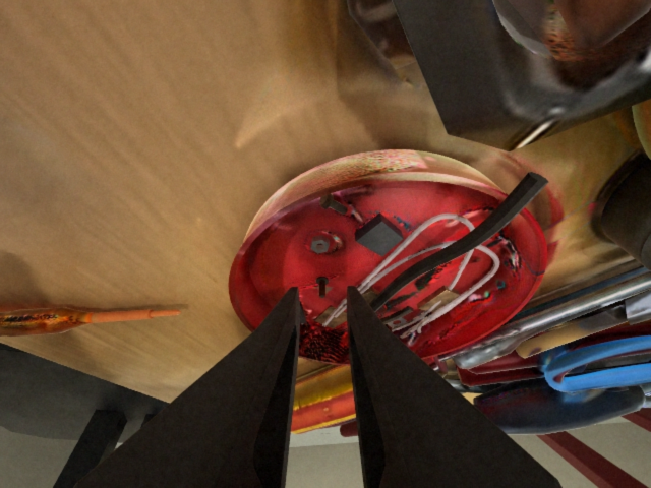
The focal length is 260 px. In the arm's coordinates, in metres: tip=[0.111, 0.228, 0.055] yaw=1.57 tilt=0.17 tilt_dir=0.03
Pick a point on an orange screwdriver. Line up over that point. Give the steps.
Orange screwdriver: pixel (33, 324)
Going straight down, the gripper lands at: (323, 279)
Offset right in the picture ≈ -0.138 m
Offset up in the picture ≈ -0.021 m
Picture right, in the arm's axes = (cos(yaw), sin(yaw)) = (cos(1.57), sin(1.57)) = (0.001, 1.000)
Picture up, in the arm's axes = (-sin(yaw), cos(yaw)) = (-1.000, 0.001)
Move = offset right × picture right + offset up × picture up = -0.138 × (0.001, 1.000) + (-0.021) × (-1.000, 0.001) = (0.021, -0.138) m
New position = tip + move = (0.111, 0.228) + (0.021, -0.138) = (0.132, 0.090) m
Distance to move = √(0.021² + (-0.138)²) = 0.140 m
Already lined up (within 0.02 m)? 0.140 ≥ 0.02, so no
